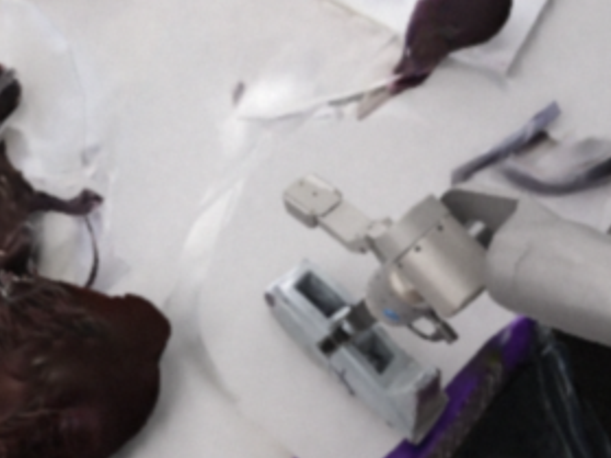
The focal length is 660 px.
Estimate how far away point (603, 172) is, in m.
0.903
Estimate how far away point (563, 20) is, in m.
1.086
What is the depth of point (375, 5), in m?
1.149
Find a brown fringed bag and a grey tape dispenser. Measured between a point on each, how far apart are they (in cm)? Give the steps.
Brown fringed bag: pixel (33, 340), depth ≈ 75.7 cm
Grey tape dispenser: pixel (388, 393), depth ≈ 72.1 cm
Offset in the image plane ≈ 40.3 cm
Depth offset = 75.7 − 72.1 = 3.6 cm
Total distance = √(offset in the image plane² + depth offset²) = √(40.3² + 3.6²) = 40.5 cm
